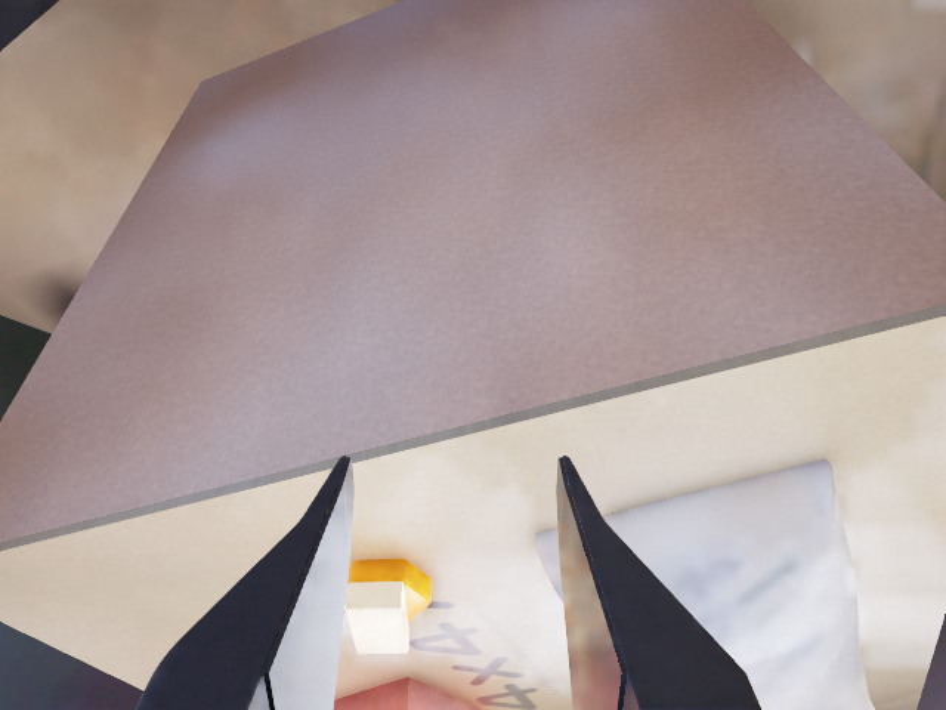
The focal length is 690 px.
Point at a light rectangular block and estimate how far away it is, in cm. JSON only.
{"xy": [383, 602], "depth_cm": 35.3}
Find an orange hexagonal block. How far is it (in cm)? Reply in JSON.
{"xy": [365, 573], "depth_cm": 36.8}
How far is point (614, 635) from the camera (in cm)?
12.9
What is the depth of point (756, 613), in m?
0.288
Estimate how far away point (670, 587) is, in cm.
30.9
